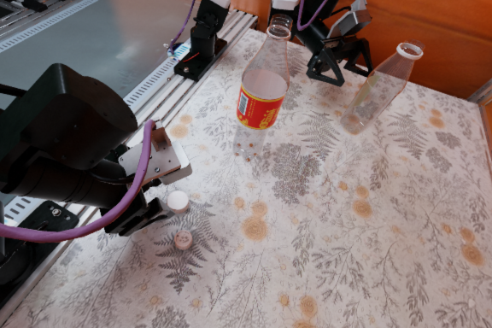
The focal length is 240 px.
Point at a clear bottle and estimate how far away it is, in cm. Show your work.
Pixel: (372, 99)
Edge pixels: (369, 73), (395, 96)
Apparent size = sqrt((395 - 369)^2 + (96 - 73)^2) = 35 px
True size: about 6.8 cm
Distance = focal length * true size / apparent size = 240 * 6.8 / 35 = 46.6 cm
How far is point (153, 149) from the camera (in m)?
0.29
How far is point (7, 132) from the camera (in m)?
0.18
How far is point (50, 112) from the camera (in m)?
0.17
